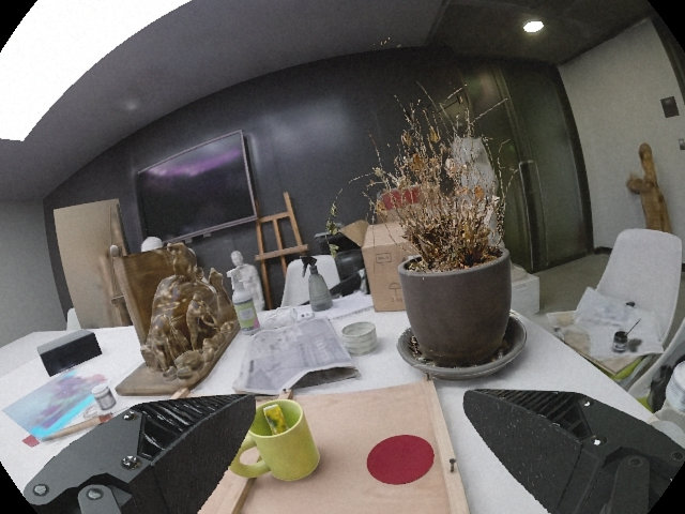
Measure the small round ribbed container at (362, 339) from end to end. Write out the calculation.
Real size ~ 7.9 cm
Edge pixels: (343, 342), (376, 335)
Size in pixels = sqrt((376 - 343)**2 + (342 - 335)**2) = 34 px
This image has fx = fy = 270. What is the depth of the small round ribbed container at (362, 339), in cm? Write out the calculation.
Distance from the camera = focal length * real size / size in pixels = 270 * 7.9 / 34 = 62.7 cm
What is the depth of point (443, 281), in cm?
42.2
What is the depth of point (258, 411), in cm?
32.4
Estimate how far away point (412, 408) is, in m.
0.392
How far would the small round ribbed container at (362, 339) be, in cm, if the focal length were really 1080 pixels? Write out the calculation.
Distance from the camera = focal length * real size / size in pixels = 1080 * 7.9 / 34 = 250.9 cm
